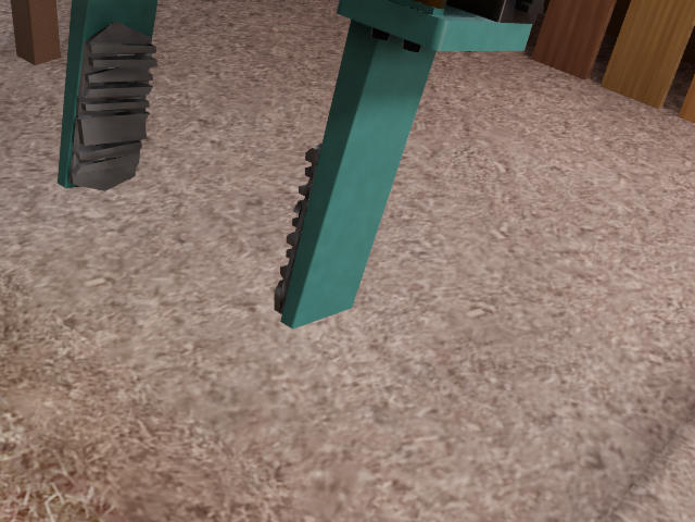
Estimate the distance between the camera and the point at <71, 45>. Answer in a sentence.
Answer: It's about 10.2 in away.
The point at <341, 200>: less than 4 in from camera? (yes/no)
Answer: No
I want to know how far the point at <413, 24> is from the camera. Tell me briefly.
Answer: About 7.2 in from the camera.
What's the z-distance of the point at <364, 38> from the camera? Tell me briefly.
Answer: Looks like 7.8 in.
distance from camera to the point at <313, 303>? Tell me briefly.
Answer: Maybe 9.0 in.
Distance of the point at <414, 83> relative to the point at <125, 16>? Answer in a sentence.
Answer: My estimate is 3.7 in.
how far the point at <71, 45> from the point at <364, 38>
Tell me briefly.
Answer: Around 4.0 in.
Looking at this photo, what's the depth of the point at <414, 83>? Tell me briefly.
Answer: Depth: 8.5 in.
